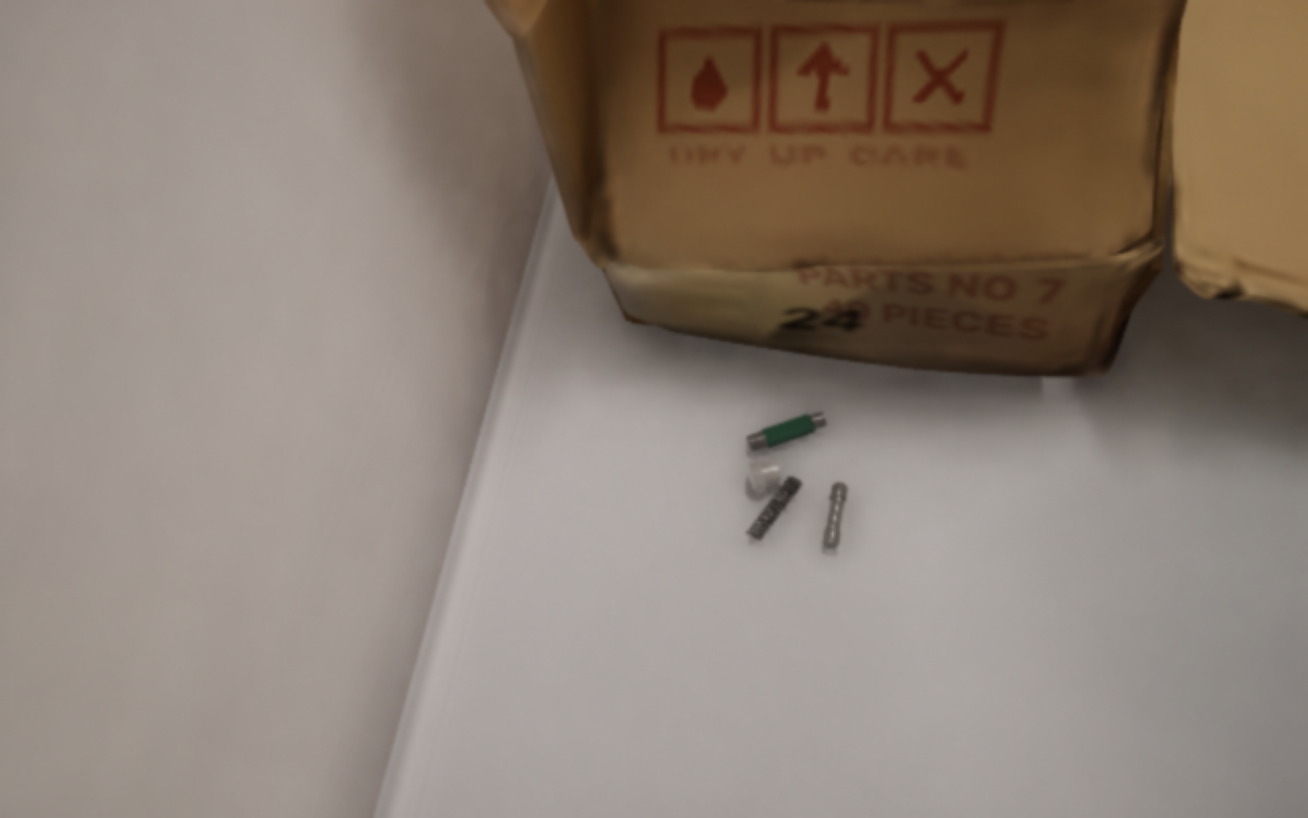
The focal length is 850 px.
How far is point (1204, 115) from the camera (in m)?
0.237
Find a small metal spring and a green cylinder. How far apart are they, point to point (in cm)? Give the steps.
Small metal spring: pixel (781, 502), depth ~ 24.4 cm
Green cylinder: pixel (769, 440), depth ~ 25.6 cm
Gap across the image ~ 1.7 cm
Depth gap = 25.6 - 24.4 = 1.2 cm
Distance = sqrt(gap across the image**2 + depth gap**2) = sqrt(1.7**2 + 1.2**2) = 2.1 cm
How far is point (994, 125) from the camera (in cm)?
20.6
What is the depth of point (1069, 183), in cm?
20.6
